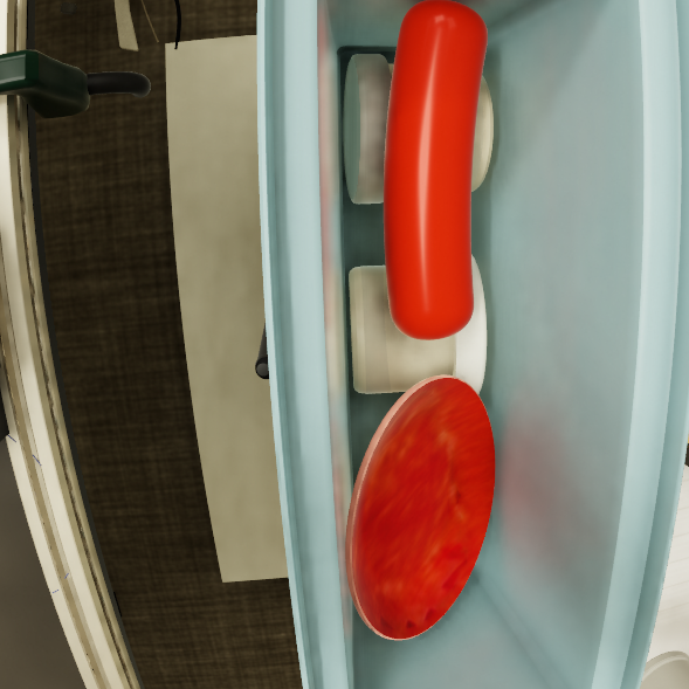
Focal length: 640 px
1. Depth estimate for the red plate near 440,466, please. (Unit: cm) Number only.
23.3
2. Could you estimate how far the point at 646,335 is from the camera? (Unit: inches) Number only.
5.9
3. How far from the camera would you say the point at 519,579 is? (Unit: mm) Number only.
231
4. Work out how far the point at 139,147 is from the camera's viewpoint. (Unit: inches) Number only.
36.7
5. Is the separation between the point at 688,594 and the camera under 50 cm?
yes
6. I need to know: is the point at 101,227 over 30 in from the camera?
yes
